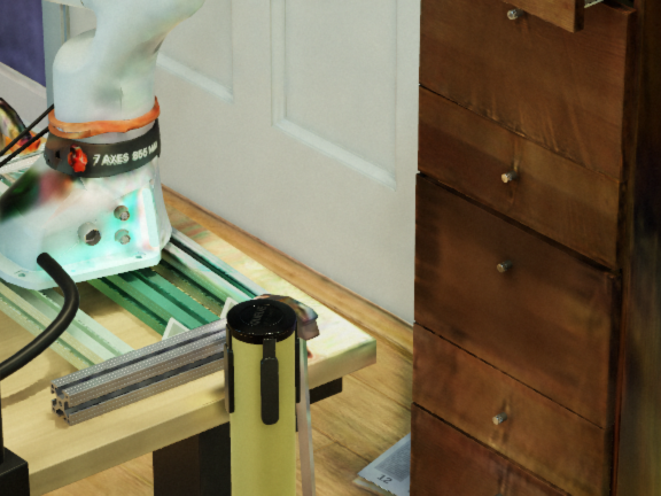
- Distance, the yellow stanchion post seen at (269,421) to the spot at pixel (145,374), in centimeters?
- That's roughly 39 cm.
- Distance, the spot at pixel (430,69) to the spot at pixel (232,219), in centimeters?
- That's roughly 124 cm.
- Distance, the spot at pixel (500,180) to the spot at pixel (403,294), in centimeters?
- That's roughly 96 cm.
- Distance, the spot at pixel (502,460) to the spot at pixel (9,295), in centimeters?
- That's roughly 89 cm.
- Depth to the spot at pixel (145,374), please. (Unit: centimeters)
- Maybe 345 cm.
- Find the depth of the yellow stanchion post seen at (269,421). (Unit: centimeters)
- It's roughly 309 cm from the lens.
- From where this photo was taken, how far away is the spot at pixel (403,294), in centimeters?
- Roughly 500 cm.
